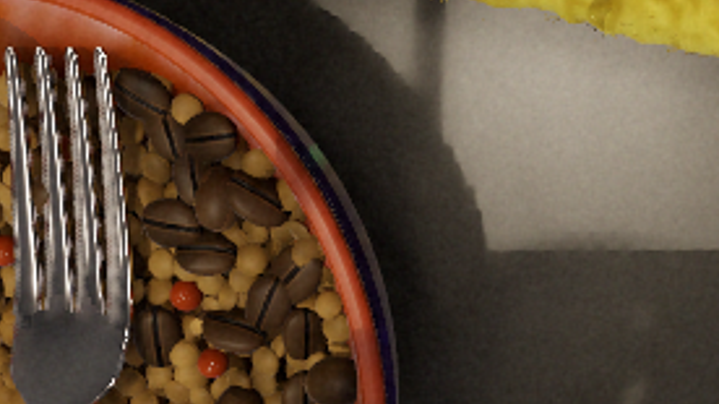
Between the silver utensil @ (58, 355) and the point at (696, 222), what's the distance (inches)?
roughly 4.7in

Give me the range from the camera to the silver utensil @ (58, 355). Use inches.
roughly 10.9in

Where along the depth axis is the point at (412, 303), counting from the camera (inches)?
roughly 11.0in

